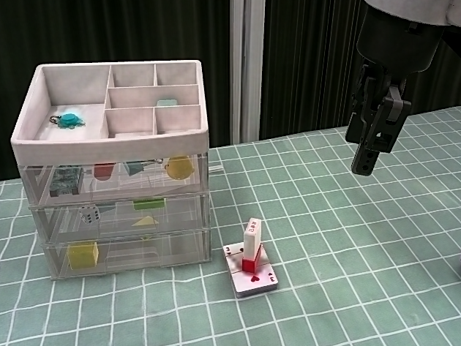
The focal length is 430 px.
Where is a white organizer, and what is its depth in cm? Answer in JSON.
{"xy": [133, 123], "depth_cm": 53.0}
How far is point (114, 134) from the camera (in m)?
0.530
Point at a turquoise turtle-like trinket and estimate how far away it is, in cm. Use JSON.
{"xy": [74, 120], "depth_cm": 54.1}
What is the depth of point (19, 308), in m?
0.523
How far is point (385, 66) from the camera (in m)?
0.401
